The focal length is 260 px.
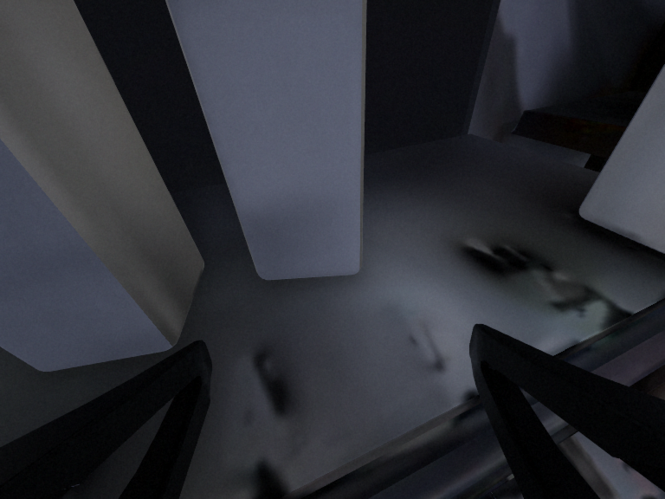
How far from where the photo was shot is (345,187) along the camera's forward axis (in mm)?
127

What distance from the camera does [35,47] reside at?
0.261 ft

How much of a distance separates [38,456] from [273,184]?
107 millimetres

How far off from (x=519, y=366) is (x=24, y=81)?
160 mm

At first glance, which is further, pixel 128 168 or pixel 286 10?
pixel 128 168

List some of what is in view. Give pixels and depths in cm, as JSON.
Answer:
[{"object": "tall box", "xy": [306, 70], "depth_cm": 9.7}]

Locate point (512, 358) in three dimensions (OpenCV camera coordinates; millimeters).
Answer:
(50, 30, 71)

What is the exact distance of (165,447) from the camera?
75mm

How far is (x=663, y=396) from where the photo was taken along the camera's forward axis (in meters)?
0.39

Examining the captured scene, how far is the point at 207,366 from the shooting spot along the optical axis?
9.5 centimetres

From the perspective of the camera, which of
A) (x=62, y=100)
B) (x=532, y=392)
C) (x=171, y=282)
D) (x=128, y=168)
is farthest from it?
(x=171, y=282)

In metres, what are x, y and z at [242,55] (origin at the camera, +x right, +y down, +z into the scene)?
(-0.033, -0.071, 0.094)

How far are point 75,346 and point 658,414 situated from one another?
0.19 m

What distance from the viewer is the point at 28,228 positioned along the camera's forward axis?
8.1 cm

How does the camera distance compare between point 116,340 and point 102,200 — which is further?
point 116,340

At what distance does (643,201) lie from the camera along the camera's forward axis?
0.17 metres

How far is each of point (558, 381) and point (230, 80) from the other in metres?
0.14

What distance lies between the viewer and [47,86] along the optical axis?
0.08m
